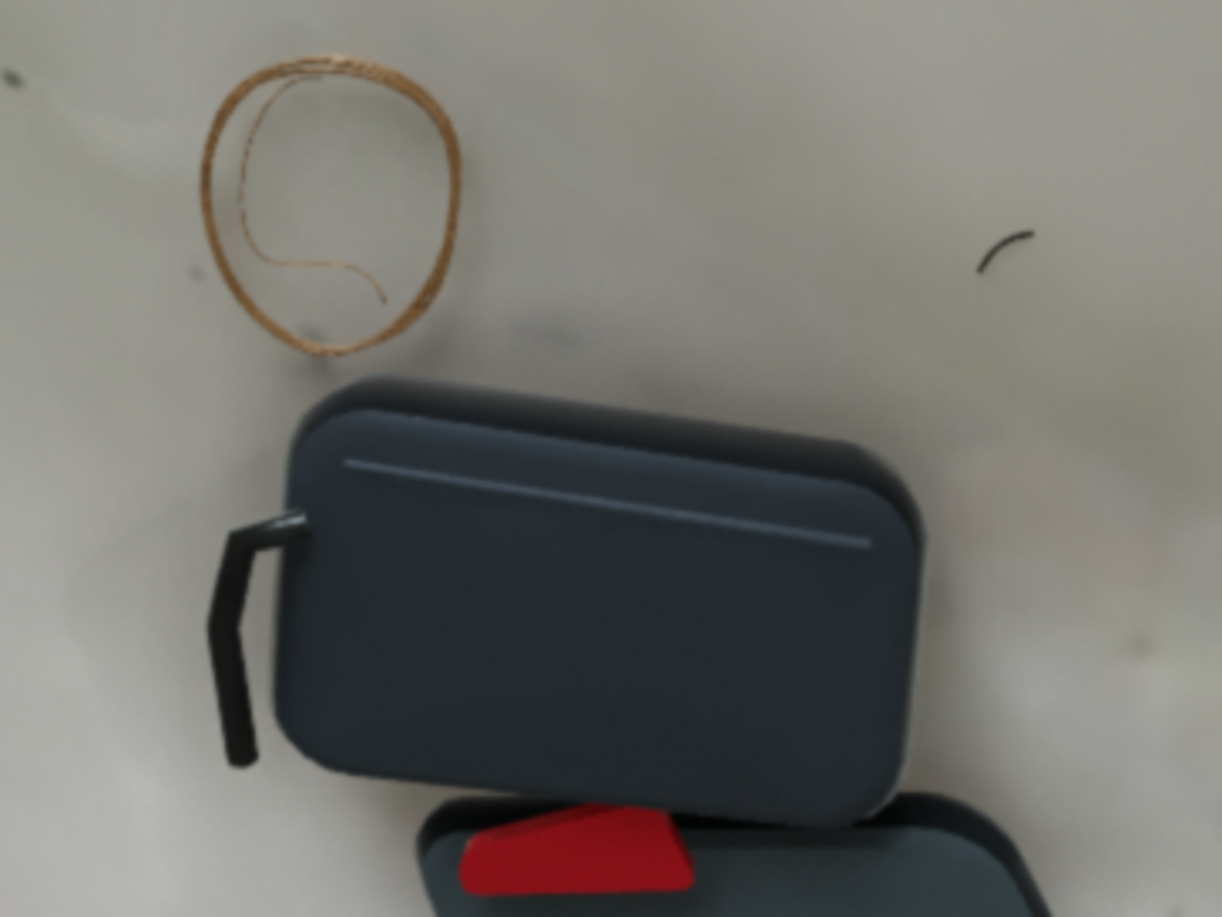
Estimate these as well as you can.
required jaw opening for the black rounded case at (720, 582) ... 1.6 inches
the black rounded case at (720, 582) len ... 2.7 inches
